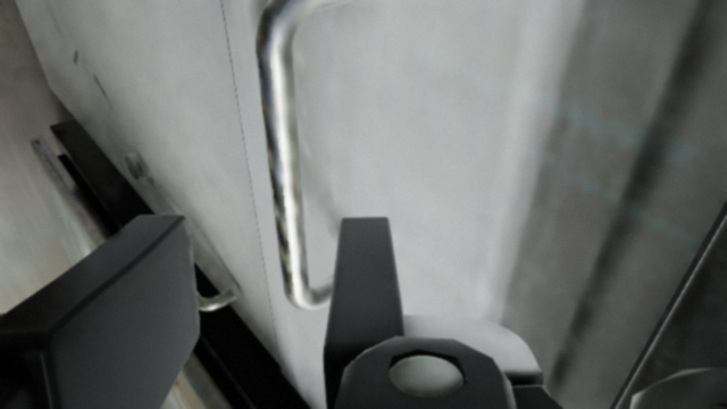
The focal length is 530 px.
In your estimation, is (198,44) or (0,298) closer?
(198,44)

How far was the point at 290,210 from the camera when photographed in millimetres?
144

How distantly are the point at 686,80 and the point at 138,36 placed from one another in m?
0.292

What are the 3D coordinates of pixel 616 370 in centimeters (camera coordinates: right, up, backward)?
(5.8, -3.8, -12.0)

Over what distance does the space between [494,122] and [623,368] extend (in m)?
0.062

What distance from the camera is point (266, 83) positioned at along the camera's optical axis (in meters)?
0.121

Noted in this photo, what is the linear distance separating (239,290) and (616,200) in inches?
11.46

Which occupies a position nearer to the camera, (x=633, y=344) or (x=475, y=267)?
(x=633, y=344)

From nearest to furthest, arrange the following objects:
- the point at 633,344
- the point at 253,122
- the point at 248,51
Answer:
the point at 633,344 → the point at 248,51 → the point at 253,122

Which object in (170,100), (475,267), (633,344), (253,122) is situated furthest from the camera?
(170,100)

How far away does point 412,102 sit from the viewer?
0.448ft

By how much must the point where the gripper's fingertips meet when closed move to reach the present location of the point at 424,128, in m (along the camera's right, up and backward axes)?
(0.031, 0.032, -0.054)

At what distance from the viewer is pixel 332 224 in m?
0.201

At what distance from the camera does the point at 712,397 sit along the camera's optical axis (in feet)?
0.109

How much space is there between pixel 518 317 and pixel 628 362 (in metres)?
0.029

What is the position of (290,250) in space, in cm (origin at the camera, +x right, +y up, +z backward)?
(-2.1, -1.3, -15.4)

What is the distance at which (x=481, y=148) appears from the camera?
12.4 cm

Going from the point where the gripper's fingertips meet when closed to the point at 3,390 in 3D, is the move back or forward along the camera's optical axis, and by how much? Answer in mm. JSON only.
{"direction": "back", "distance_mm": 41}

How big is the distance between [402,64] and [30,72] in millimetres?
791

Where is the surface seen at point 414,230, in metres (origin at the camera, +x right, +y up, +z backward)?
(0.015, -0.008, -0.160)

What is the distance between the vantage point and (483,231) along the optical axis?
0.136m

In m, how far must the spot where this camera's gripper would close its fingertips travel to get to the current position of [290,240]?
0.069

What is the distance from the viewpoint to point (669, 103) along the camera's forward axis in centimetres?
8.7

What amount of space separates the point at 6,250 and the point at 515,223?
94.5cm

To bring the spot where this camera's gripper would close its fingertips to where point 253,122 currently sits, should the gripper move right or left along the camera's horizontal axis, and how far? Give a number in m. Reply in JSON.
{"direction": "left", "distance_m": 0.031}

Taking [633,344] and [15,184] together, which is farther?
[15,184]

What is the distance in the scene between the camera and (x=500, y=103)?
11.4 centimetres
